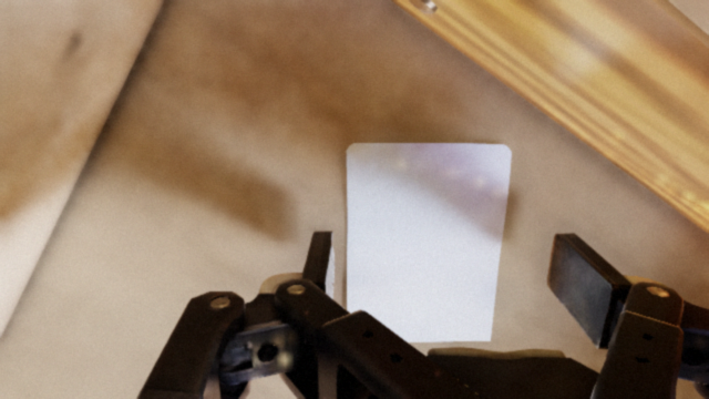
**Of the two, the spot at (624, 345) and the small white card @ (437, 261), which one is farther back?**
The small white card @ (437, 261) is further away.

**What's nearer the camera in this picture, the spot at (557, 178) or the spot at (236, 300)?**
Looks like the spot at (236, 300).

**Camera distance of the spot at (22, 344)? Report lengths in cm.**
About 19.2 cm.

**What distance is the spot at (332, 394) from the camera at? Report lengths in cm.**
Roughly 9.9 cm.

**Please give distance of the small white card @ (437, 261) from the spot at (403, 244). Report lengths in cm.**
Looks like 1.5 cm.

**Find the distance between the spot at (403, 244) and the camera. Report lengths in cm.**
That's 17.6 cm.

**What's the 3D distance the spot at (332, 394) to the spot at (624, 345)? Report lengths in cm.**
6.1 cm or so.

**How far off is the spot at (189, 105) from whoever took this picture? Report lengths in cm.**
Roughly 15.8 cm.

